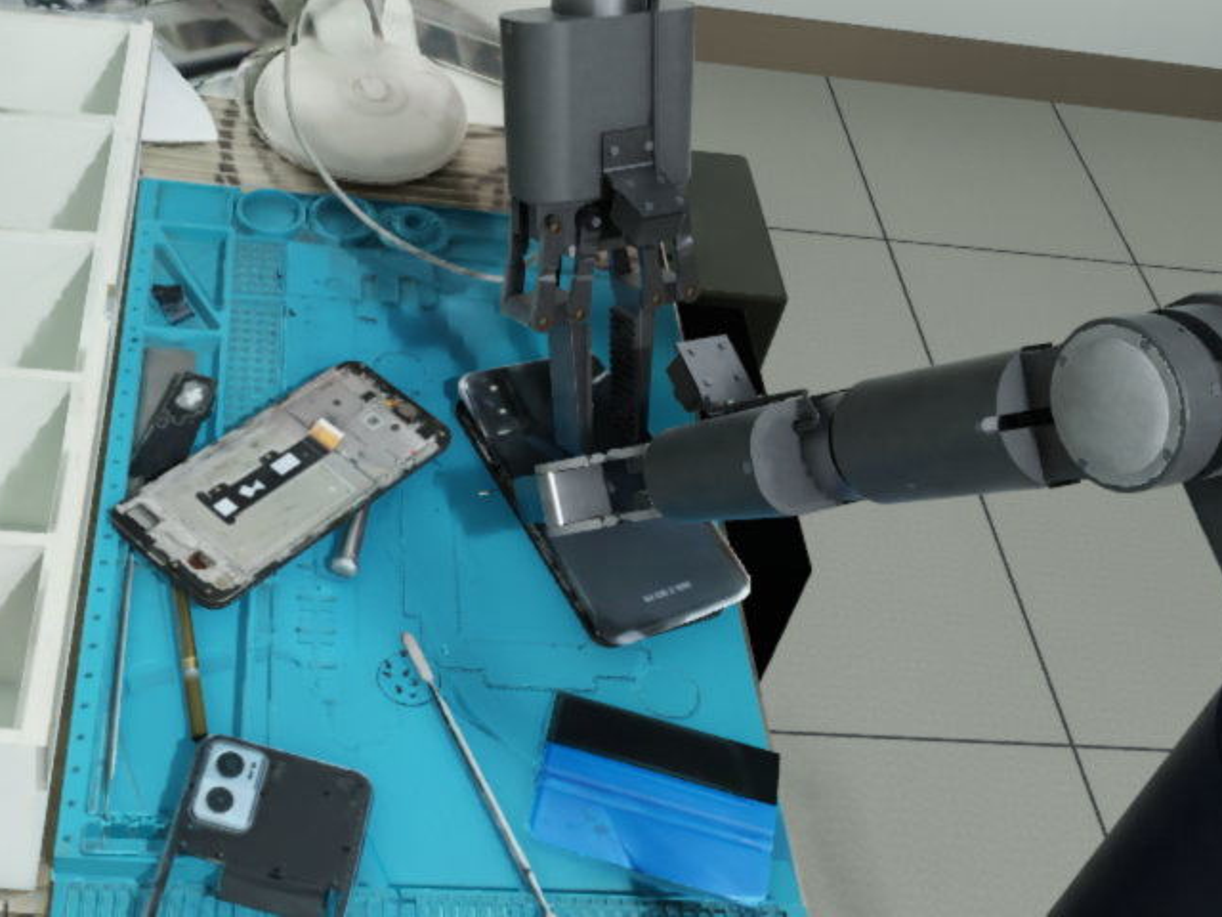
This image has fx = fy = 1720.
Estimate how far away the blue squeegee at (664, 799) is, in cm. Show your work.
True size ≈ 10.2 cm
Edge pixels: (540, 764), (775, 831)
Apparent size = sqrt((775 - 540)^2 + (831 - 764)^2) = 244 px
Depth = focal length * true size / apparent size = 1720 * 10.2 / 244 = 71.9 cm
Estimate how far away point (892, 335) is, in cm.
218.7
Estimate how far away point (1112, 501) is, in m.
2.029
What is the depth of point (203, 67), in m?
1.047
